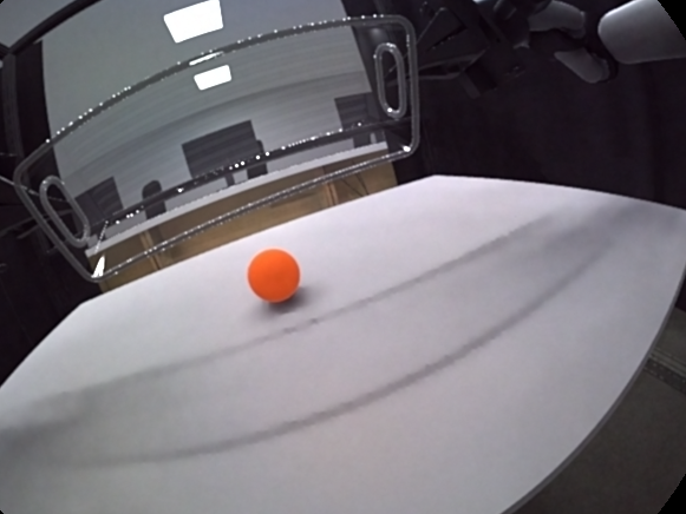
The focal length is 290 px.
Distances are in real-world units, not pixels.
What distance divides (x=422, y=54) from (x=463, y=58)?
0.032m

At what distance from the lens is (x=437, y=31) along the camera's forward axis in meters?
0.156

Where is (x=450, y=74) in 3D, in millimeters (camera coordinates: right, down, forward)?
(96, -159, 204)

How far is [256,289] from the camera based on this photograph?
19.7 cm

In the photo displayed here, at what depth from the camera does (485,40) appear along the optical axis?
0.151m

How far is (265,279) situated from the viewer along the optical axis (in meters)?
0.192

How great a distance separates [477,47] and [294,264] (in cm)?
21.2

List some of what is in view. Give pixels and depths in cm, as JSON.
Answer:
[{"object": "orange ping pong ball", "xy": [272, 281], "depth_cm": 19.3}, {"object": "clear plastic bin", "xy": [168, 178], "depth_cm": 19.6}]

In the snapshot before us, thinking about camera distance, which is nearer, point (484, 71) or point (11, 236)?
point (11, 236)

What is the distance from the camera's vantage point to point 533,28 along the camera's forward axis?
156 mm

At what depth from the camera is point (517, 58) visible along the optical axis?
15.3 cm

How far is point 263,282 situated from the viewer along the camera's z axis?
193 millimetres

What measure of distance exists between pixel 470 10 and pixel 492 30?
23mm

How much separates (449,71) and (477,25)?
52mm

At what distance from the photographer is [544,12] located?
0.441ft

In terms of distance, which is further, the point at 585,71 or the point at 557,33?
the point at 585,71

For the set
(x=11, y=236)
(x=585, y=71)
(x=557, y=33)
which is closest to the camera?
(x=11, y=236)

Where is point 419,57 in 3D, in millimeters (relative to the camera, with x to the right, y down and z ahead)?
(58, -147, 170)
